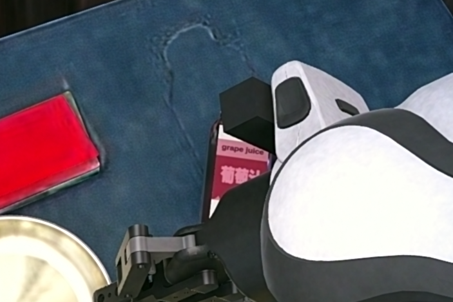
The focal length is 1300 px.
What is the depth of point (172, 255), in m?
0.76
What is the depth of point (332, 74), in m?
1.11
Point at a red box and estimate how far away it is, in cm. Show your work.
Pixel: (10, 159)
Edges: (1, 118), (34, 200)
Size in pixels = sqrt((34 - 1)^2 + (200 - 118)^2) = 88 px
Actual size ≈ 7.5 cm
Distance from the camera = focal length * actual size / size in pixels = 1300 * 7.5 / 88 = 110.8 cm
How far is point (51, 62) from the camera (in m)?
1.10
